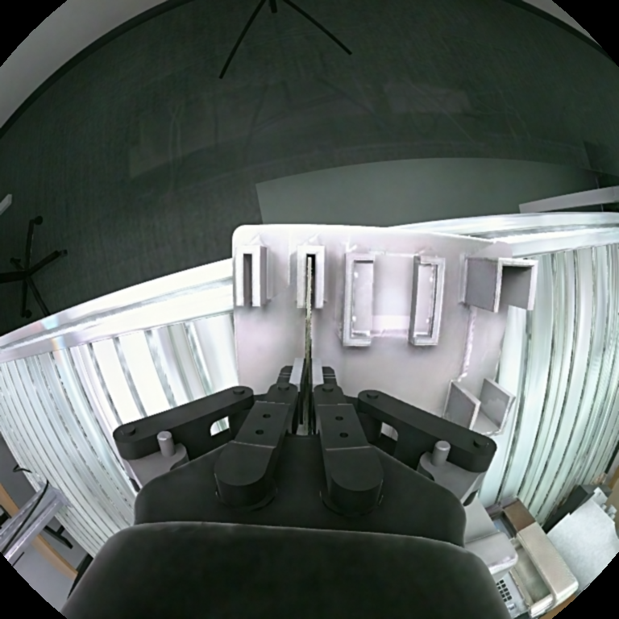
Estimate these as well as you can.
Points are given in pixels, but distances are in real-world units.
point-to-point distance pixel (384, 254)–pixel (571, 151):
72 in
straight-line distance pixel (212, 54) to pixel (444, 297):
58 in
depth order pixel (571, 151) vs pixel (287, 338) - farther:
pixel (571, 151)
